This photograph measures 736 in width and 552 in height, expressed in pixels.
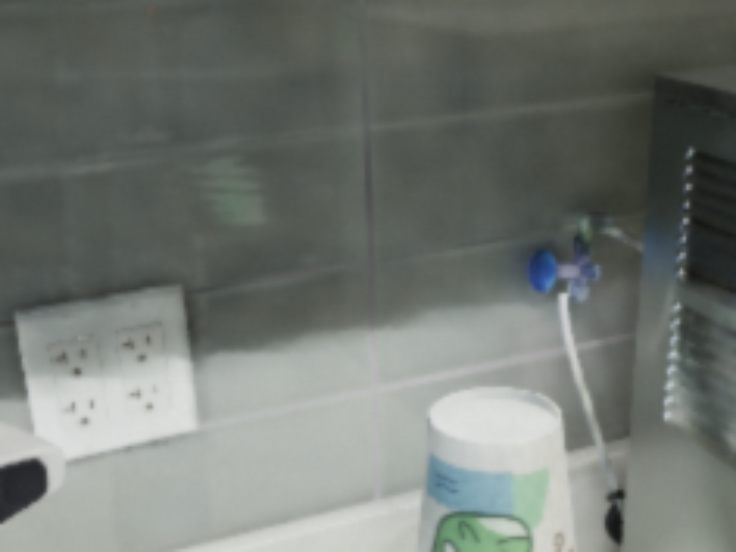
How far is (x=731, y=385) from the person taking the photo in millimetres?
810

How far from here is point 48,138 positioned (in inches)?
29.71

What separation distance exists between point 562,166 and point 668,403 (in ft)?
0.66

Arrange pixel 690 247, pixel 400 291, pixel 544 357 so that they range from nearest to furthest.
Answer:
pixel 690 247
pixel 400 291
pixel 544 357

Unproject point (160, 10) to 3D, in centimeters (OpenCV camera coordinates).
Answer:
(-13.5, -17.2, 76.0)

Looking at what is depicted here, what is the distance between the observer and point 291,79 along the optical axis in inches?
31.83

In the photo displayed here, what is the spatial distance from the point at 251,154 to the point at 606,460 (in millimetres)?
401

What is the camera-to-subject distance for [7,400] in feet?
2.60

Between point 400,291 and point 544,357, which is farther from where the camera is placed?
point 544,357

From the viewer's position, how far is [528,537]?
505 millimetres

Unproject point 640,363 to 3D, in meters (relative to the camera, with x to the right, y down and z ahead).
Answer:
(0.214, 0.069, 0.906)

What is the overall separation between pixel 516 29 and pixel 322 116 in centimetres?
16.4

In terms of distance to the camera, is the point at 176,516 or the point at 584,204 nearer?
the point at 176,516

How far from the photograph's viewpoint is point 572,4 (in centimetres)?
87.9

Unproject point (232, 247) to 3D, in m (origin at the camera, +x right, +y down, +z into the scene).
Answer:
(-0.097, -0.020, 0.827)

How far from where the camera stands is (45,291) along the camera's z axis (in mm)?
782

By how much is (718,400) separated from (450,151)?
268 mm

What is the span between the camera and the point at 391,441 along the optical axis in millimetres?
929

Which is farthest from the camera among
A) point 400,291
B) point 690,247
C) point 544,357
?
point 544,357

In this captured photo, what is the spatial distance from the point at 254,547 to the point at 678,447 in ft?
1.09

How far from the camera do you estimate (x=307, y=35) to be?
804 millimetres

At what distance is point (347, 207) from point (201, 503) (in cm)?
25.2
